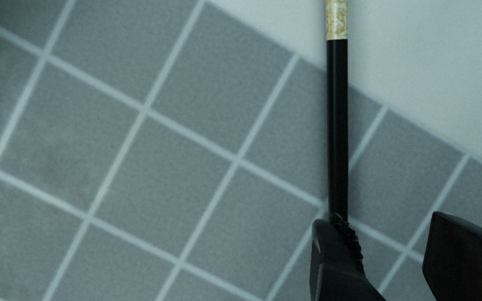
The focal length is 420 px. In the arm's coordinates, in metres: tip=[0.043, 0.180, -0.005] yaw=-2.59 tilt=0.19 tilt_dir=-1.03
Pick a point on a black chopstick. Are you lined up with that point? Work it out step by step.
Black chopstick: pixel (338, 61)
Where the gripper would land: (339, 201)
Offset right in the image ≈ -0.001 m
Offset up in the image ≈ 0.052 m
Image right, in the arm's axes = (cos(yaw), sin(yaw)) = (cos(-2.59), sin(-2.59)) = (-0.852, -0.524)
Image up, in the arm's axes = (-sin(yaw), cos(yaw)) = (0.524, -0.852)
Move = offset right × image right + offset up × image up = -0.001 × (-0.852, -0.524) + 0.052 × (0.524, -0.852) = (0.028, -0.044) m
New position = tip + move = (0.043, 0.180) + (0.028, -0.044) = (0.071, 0.136) m
Distance to move = √(0.028² + (-0.044)²) = 0.052 m
Lined up (within 0.02 m)? 0.052 ≥ 0.02, so no
